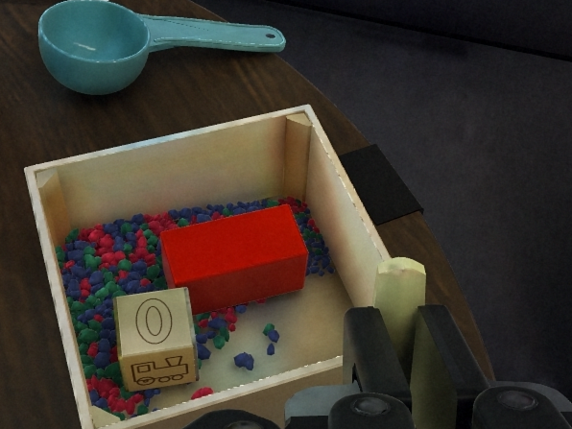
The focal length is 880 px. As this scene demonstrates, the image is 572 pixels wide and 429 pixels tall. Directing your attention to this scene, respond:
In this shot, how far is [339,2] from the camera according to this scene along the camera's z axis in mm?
1509

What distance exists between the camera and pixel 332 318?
0.401 meters

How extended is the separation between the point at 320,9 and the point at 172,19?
1061 millimetres

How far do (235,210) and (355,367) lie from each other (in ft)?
0.940

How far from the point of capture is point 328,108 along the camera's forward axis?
1.621ft

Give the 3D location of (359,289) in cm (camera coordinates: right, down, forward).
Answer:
(3.3, 3.3, 39.1)

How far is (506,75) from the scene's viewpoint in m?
1.449

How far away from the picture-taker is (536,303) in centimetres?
119.1

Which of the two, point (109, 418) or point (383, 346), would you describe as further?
point (109, 418)

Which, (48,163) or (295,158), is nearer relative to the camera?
(48,163)

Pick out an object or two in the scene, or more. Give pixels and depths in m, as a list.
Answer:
- teal measuring scoop (110, 43): 0.508 m
- red block (208, 262): 0.375 m
- toy letter block (146, 363): 0.352 m

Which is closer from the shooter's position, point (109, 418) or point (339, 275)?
point (109, 418)

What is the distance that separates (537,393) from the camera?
5.05 inches

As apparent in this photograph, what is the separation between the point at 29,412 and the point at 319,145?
0.170m

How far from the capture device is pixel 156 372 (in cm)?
35.9

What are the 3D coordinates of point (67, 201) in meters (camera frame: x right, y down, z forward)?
(-0.098, -0.006, 0.396)

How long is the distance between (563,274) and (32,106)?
91.3cm

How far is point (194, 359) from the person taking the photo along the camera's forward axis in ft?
1.171
